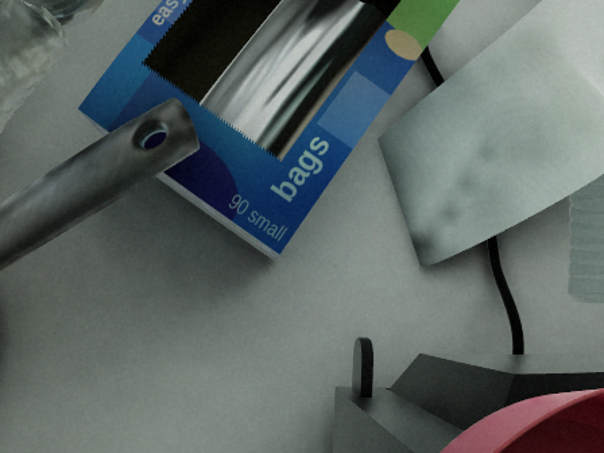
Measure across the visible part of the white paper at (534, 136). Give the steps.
Real size: about 10.5 cm
Opposite edges: (467, 62), (580, 188)
Size in the image = sqrt((580 - 467)^2 + (188 - 62)^2) = 169 px
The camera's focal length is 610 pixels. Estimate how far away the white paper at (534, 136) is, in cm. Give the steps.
Distance = focal length * real size / size in the image = 610 * 10.5 / 169 = 37.9 cm
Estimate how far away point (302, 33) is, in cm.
31.4
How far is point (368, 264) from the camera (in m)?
0.376
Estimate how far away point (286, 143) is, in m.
0.312
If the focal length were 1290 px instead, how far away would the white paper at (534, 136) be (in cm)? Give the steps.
Distance = focal length * real size / size in the image = 1290 * 10.5 / 169 = 80.1 cm
